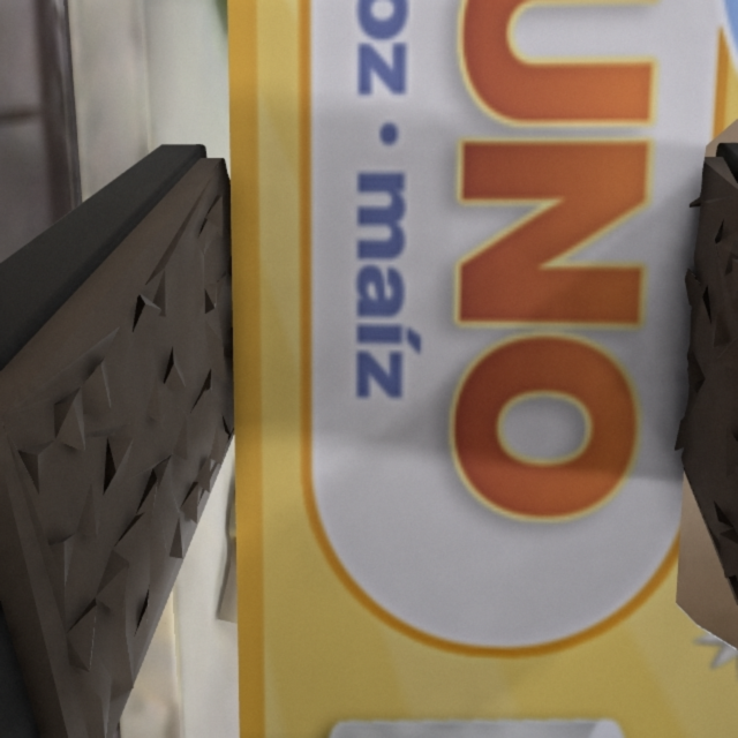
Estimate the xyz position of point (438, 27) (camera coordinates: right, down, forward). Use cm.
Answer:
(0.6, -2.8, 7.2)

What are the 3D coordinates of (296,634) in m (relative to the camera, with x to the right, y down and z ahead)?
(-0.007, 0.025, 0.081)

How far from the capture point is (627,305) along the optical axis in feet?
0.242

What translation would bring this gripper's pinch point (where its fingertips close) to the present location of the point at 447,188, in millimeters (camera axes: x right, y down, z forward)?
(-1, -7, -8)

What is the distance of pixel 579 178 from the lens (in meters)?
0.073

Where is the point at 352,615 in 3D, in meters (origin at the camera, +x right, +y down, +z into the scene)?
(-0.002, 0.023, 0.080)

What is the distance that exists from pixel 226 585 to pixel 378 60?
0.405 ft

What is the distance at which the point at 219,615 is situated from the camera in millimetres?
167

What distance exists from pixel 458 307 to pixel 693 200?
2.1cm

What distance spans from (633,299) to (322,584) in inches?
1.47

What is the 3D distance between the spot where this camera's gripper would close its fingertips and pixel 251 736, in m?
0.046

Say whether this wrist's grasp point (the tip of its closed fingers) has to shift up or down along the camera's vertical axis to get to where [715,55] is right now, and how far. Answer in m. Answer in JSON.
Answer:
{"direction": "up", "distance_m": 0.017}

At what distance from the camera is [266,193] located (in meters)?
0.075

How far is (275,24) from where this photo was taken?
2.87 inches

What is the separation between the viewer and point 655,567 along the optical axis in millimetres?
77

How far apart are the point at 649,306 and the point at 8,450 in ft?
0.174

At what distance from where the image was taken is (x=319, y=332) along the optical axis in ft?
0.251

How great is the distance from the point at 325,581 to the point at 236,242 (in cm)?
3.1

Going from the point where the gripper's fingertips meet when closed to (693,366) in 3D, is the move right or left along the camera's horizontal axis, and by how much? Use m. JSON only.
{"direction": "right", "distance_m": 0.019}

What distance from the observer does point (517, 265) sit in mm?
74

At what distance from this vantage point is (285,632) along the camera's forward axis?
81mm
